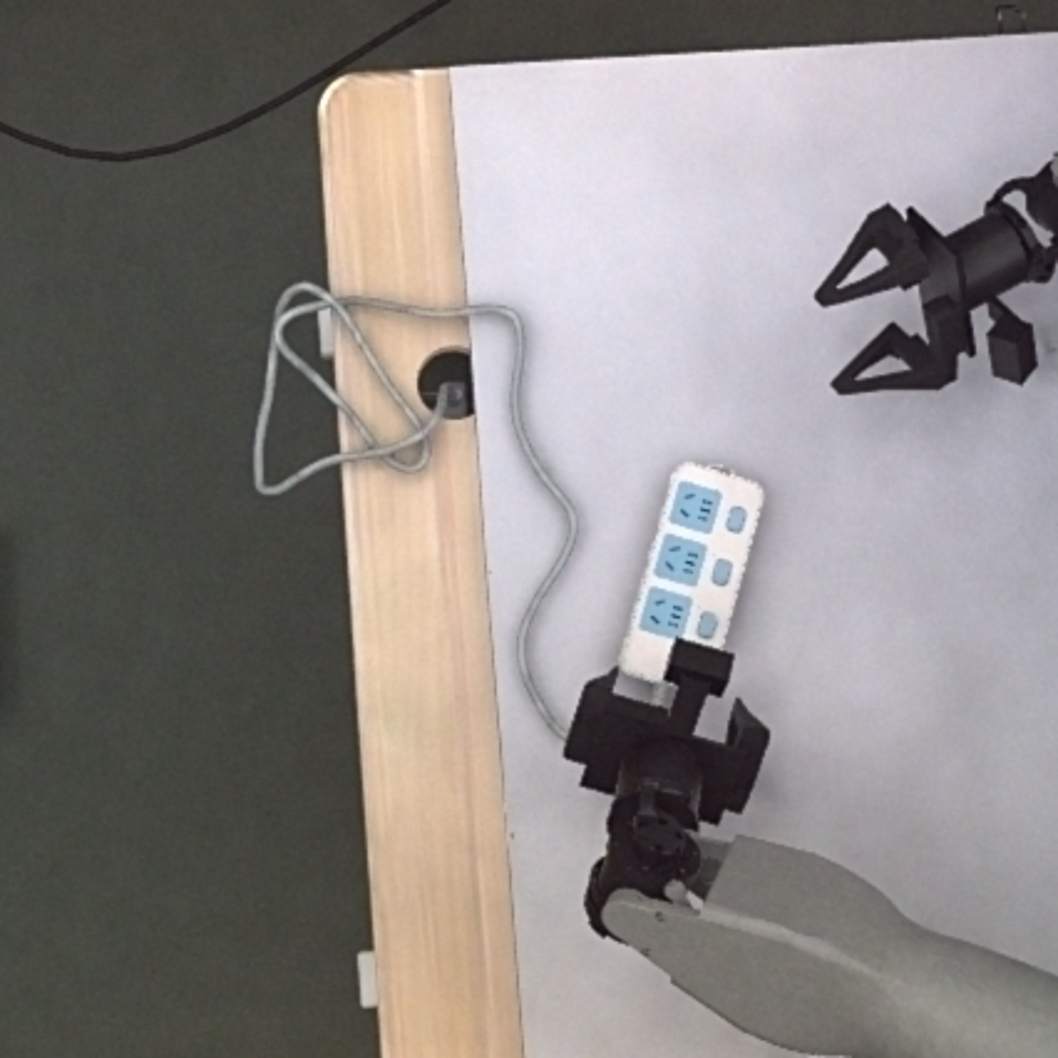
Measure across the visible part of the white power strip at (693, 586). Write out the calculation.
Actual size ≈ 7.2 cm
Edges: (643, 572), (734, 598)
Apparent size = √((734 - 643)² + (598 - 572)²) = 95 px
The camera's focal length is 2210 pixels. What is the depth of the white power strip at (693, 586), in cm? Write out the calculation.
Distance from the camera = focal length · actual size / apparent size = 2210 · 7.2 / 95 = 167.5 cm
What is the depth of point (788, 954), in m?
1.363
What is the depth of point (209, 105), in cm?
240.2
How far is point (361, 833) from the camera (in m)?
2.290
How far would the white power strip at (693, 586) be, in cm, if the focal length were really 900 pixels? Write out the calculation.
Distance from the camera = focal length · actual size / apparent size = 900 · 7.2 / 95 = 68.2 cm
